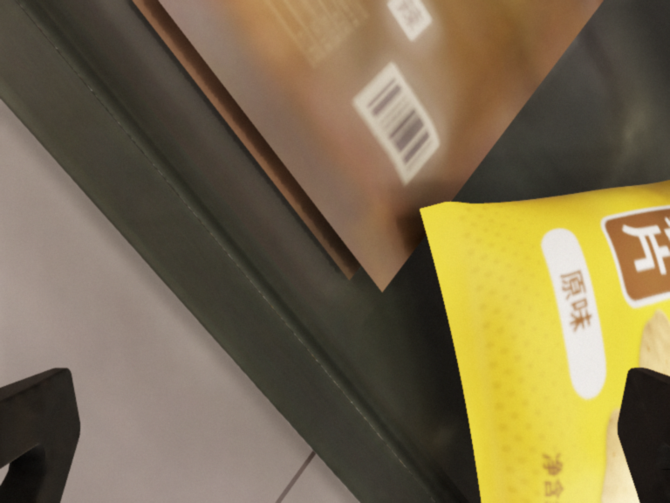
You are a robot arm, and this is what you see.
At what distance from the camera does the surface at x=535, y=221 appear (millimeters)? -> Approximately 263 millimeters.
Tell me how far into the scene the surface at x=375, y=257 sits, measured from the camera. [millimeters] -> Roughly 255 millimeters from the viewpoint.
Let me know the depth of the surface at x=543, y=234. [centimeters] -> 26.2 centimeters.
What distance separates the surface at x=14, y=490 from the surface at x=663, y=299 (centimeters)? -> That's roughly 24.9 centimeters.
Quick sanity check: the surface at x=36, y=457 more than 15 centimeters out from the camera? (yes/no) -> no
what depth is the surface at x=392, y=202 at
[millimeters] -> I'd say 261 millimeters.
